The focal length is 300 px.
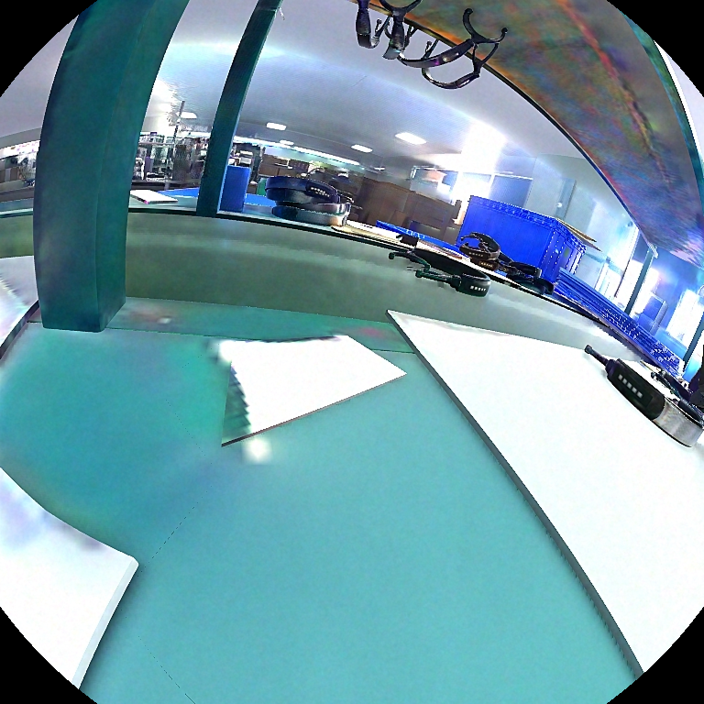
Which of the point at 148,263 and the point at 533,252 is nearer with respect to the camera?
the point at 148,263

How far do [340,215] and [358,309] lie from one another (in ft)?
1.472

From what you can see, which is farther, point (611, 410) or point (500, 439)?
point (611, 410)

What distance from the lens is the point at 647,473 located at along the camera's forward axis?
0.375 feet

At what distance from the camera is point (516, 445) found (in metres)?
0.115

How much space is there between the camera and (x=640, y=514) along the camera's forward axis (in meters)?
0.083

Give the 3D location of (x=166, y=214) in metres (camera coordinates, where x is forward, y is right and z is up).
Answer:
(0.425, -0.332, 0.245)

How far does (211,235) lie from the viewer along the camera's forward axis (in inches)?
13.53

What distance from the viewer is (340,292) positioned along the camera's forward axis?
10.21 inches

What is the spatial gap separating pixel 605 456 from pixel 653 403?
0.576 feet

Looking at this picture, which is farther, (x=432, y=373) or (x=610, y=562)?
(x=432, y=373)

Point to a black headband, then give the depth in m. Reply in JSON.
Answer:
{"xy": [677, 425], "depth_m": 0.168}

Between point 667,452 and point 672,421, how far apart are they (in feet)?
0.196

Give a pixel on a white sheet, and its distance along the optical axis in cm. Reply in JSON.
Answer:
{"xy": [284, 384], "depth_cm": 11.4}

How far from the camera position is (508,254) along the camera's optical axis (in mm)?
1442

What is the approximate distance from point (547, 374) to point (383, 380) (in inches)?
6.20

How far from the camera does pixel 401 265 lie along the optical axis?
471 millimetres

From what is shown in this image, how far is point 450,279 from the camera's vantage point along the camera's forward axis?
415mm

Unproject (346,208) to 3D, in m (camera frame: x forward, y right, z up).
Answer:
(0.619, -0.013, 0.322)
